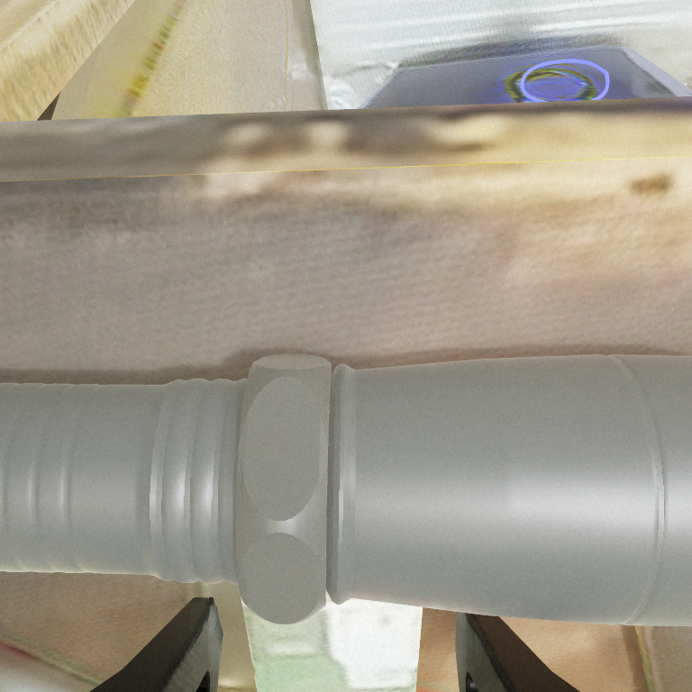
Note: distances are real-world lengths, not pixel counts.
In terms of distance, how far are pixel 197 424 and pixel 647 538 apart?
0.187 ft

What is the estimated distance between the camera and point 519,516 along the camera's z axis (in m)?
0.09

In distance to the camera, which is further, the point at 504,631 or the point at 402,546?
the point at 504,631

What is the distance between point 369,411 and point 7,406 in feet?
0.16

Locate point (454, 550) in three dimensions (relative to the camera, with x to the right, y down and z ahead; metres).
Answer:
(0.013, 0.025, 0.089)

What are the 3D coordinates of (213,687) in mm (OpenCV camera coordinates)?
(-26, 67, 143)

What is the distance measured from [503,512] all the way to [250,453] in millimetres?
31

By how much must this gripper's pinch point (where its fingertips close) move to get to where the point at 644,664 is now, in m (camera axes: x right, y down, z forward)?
(0.068, 0.013, 0.011)

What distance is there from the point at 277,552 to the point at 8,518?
0.114 ft

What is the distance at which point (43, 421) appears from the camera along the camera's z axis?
0.10 meters

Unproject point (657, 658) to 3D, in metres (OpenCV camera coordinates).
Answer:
(0.065, 0.065, 0.152)

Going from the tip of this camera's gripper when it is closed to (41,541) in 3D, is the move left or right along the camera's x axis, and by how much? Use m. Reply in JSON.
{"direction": "left", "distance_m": 0.037}

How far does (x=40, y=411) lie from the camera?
9.6 cm

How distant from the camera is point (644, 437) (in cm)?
8.9

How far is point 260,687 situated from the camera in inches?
5.88

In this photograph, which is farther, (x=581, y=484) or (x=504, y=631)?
(x=504, y=631)

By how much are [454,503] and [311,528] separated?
0.058 feet

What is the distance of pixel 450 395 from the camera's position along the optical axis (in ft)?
0.31

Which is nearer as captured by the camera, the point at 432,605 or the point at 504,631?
the point at 432,605

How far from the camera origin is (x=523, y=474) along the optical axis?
88mm

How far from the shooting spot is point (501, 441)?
0.09m

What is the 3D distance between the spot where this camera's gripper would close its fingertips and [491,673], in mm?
43

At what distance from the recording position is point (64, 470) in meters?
0.09

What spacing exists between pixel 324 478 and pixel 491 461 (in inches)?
0.80
